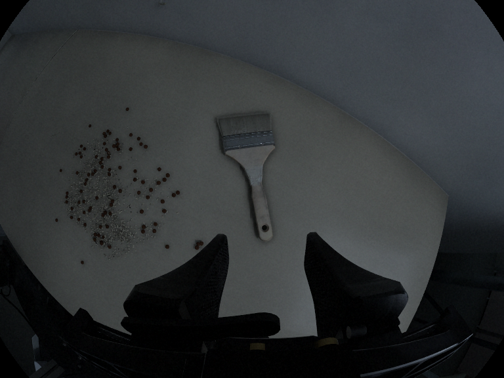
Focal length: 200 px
Does point (231, 141) lie left or right of the jaws? Answer in JSON. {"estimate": "left"}
If I want the fingers aimed exactly at the paint brush at (239, 131), how do I shift them without going forward in mm? Answer in JSON. Positive means left and down. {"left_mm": 44, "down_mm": -53}
To aim at point (440, 61), where should the TCP go, across and up or down in mm? Answer in JSON. Count left and down as positive. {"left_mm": -267, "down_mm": -200}
From fingertips to point (106, 207), what's the distance in mm? Answer in JSON. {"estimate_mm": 341}
in gripper frame, up/down to point (231, 141) in mm? Answer in JSON. Count down as positive. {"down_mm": -36}
What's the approach-axis offset to the paint brush at (239, 131) from the fingertips in mm? Answer in JSON. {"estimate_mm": 262}
